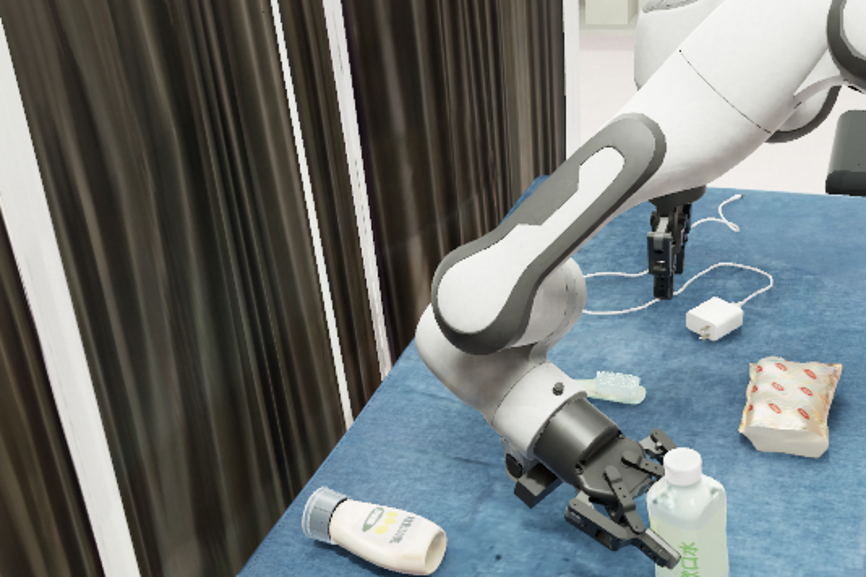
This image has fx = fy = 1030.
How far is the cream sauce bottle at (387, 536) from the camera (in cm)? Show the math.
Physical size ~ 12.4 cm
Edges: (329, 517), (443, 555)
Size in the image = sqrt((443 - 329)**2 + (555 - 517)**2) = 120 px
Depth = focal length * physical size / size in the image = 1030 * 12.4 / 120 = 106.4 cm
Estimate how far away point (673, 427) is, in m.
1.192
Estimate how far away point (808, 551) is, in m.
1.012
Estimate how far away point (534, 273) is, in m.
0.893
